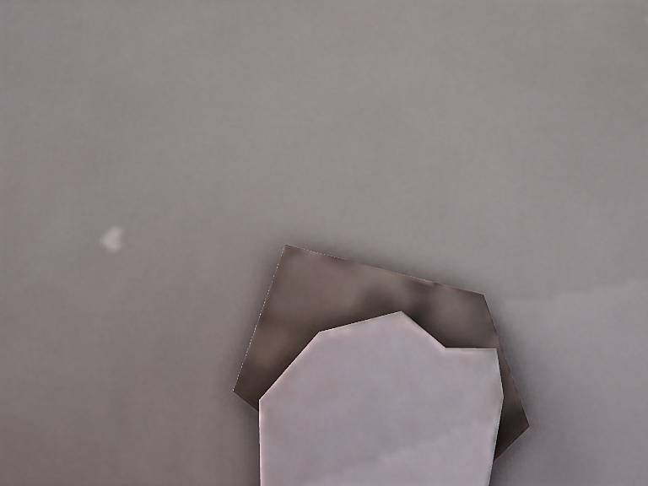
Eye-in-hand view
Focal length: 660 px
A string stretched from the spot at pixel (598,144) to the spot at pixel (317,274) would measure 5.5 centimeters.
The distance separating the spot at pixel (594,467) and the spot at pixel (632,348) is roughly 2.0 centimeters.
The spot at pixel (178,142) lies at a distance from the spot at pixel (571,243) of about 7.1 centimeters.
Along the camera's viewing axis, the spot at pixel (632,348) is 10.6 centimeters out.
